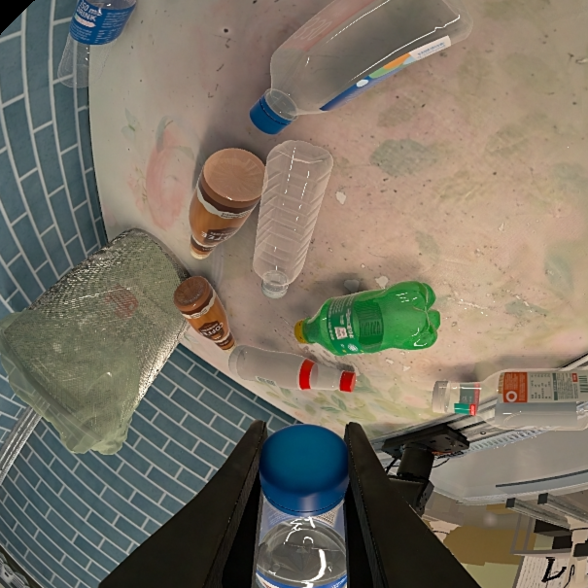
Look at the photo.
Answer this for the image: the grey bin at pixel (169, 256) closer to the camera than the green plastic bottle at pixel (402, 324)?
no

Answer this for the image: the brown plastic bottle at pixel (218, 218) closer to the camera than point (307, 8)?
no

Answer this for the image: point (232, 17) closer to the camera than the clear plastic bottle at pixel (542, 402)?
yes

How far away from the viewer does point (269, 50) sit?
Depth: 17.3 centimeters.

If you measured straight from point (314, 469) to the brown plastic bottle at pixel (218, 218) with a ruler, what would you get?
They're about 21.3 centimeters apart.

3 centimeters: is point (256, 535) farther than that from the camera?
yes

